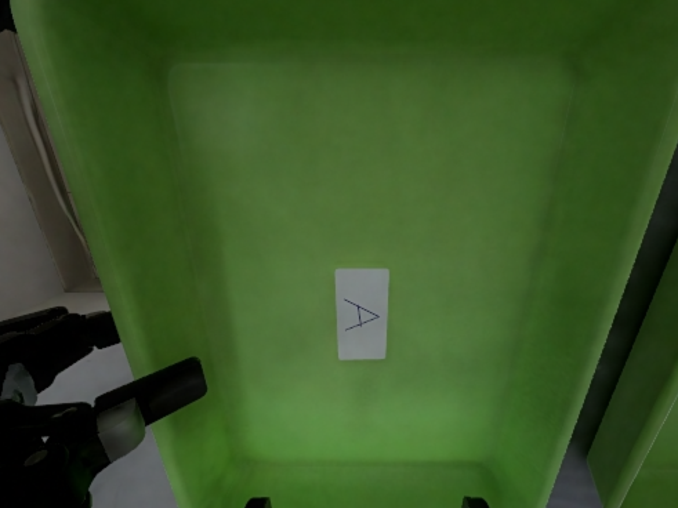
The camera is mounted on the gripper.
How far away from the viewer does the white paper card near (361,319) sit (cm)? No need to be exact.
Approximately 20 cm
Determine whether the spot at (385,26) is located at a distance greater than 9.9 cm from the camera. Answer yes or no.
Yes
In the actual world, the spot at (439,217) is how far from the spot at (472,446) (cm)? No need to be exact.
Approximately 21 cm
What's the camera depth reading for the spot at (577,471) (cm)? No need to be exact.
Approximately 23 cm
